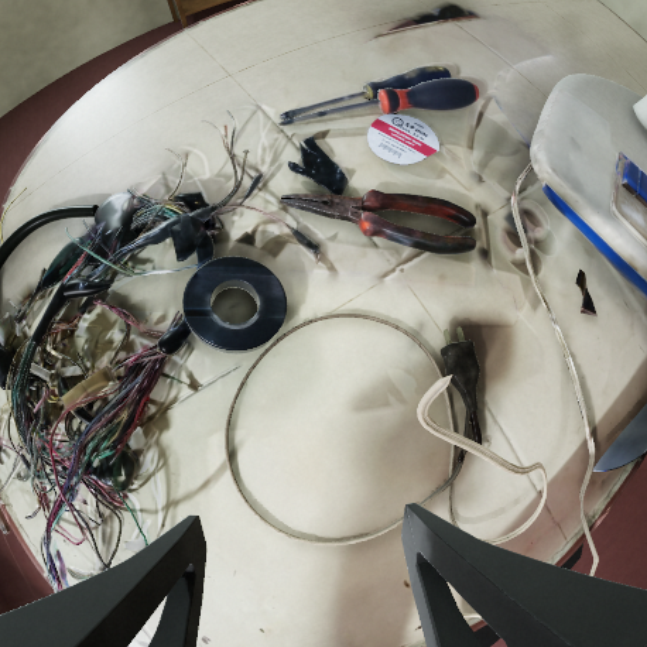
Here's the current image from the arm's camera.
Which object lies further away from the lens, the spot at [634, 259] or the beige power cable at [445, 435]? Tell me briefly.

The spot at [634, 259] is farther.

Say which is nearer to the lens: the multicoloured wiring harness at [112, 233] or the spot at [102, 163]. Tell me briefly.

It looks like the multicoloured wiring harness at [112, 233] is nearer.

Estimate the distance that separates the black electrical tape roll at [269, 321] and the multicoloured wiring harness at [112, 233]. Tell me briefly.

Around 0.159m, point to point.

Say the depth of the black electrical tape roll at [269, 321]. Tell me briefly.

Approximately 0.267m.

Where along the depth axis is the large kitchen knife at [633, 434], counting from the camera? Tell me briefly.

It's about 0.246m away.

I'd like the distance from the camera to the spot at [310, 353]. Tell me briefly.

Looks like 0.281m.

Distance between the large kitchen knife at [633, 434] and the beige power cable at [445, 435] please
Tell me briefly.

Roughly 0.241m.

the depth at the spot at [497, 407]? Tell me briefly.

I'd say 0.272m.

